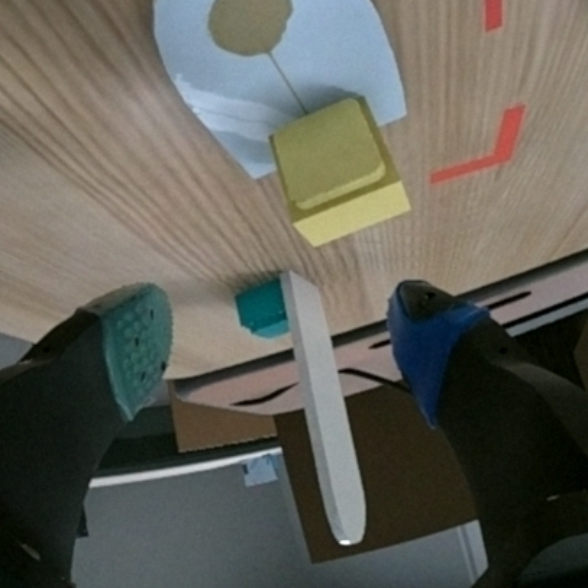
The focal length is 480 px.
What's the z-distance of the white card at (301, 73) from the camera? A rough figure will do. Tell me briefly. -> It's about 5 inches away.
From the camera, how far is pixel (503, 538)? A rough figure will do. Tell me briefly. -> 3 inches from the camera.
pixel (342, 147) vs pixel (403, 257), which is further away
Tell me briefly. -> Pixel (403, 257) is deeper.
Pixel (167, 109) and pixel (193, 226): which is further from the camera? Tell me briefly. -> Pixel (193, 226), I'd say.
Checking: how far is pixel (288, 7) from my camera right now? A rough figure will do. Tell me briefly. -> Around 4 inches.
